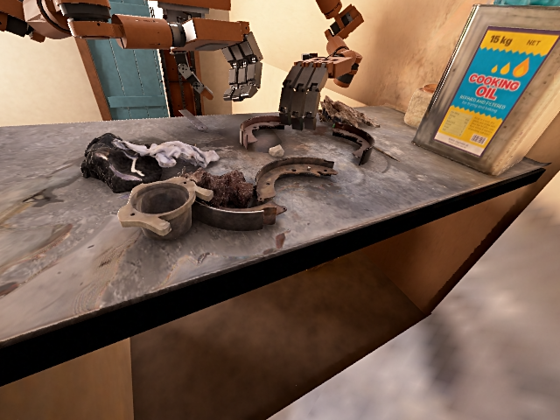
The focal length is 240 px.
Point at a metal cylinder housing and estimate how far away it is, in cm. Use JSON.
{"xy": [173, 207], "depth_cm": 38.7}
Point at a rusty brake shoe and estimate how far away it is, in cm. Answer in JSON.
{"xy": [263, 218], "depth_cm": 37.8}
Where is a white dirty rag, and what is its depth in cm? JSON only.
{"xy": [189, 152], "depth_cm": 46.7}
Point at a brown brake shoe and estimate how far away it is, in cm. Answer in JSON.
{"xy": [345, 132], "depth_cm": 71.6}
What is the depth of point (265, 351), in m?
0.991
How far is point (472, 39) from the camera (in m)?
0.576
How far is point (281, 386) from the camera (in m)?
0.902
